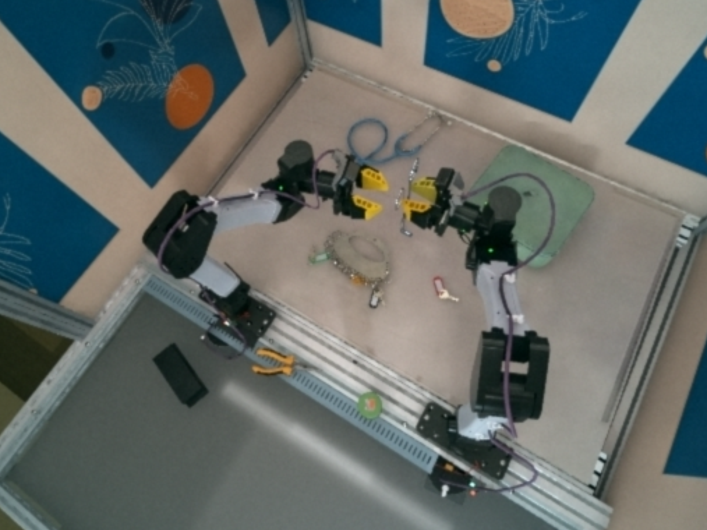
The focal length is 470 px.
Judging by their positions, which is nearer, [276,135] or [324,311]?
[324,311]

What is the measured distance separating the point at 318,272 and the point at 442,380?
0.396 m

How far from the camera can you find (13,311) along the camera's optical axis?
949 mm

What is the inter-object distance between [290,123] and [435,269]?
0.613 meters

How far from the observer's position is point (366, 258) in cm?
119.6

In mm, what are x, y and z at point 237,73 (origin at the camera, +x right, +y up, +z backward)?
(-313, 519, -1240)

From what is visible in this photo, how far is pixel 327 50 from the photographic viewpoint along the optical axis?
4.642ft

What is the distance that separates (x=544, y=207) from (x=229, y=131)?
874 mm

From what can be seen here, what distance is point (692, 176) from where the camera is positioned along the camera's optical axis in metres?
1.105

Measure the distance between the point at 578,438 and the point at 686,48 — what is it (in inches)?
31.42

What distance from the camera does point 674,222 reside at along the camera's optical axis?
1.179 meters

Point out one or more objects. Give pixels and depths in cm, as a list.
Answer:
- black rectangular block (179, 382): 107.7 cm
- silver metal keyring (371, 268): 117.4 cm

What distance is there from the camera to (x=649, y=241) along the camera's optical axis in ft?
3.822

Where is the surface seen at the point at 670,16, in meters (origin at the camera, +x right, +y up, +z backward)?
(0.565, 0.445, -0.829)

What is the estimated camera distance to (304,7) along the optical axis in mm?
1302

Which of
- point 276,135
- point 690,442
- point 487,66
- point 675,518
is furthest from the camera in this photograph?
point 276,135

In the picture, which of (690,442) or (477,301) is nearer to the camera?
(690,442)

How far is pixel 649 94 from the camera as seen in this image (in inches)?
38.62
